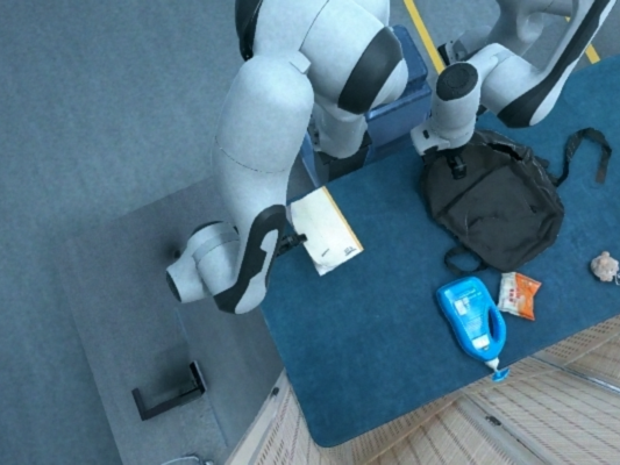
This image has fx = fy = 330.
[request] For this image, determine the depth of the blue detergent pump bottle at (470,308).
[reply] 91 cm.
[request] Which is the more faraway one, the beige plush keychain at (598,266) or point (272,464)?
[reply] The beige plush keychain at (598,266).
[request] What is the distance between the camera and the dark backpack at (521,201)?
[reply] 97 cm.
